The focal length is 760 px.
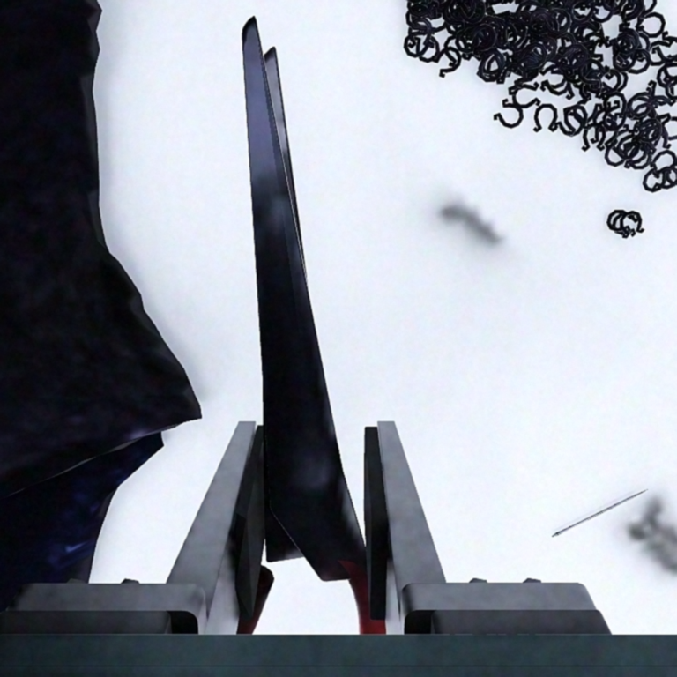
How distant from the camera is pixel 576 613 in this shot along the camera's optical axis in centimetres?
10.3

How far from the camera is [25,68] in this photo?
0.200m

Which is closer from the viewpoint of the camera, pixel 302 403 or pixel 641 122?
pixel 302 403

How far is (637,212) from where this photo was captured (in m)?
0.246

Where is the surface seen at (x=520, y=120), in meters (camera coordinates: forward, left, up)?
(0.237, -0.057, 0.068)

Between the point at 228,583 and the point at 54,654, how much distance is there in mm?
45

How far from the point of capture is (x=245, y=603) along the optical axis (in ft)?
0.472

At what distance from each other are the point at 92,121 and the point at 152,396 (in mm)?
85

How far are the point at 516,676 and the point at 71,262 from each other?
18.3 centimetres

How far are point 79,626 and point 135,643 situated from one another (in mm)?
12

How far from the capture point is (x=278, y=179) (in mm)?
129

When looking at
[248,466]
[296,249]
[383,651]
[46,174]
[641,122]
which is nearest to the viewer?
[383,651]

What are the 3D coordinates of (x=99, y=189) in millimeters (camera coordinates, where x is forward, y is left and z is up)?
(236, 74, 46)

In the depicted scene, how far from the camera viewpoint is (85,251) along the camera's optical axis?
0.753 ft

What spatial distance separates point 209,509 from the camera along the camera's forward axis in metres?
0.141

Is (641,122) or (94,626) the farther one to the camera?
(641,122)

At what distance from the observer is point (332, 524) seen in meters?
0.164

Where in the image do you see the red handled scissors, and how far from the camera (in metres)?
[305,513], 0.162 metres
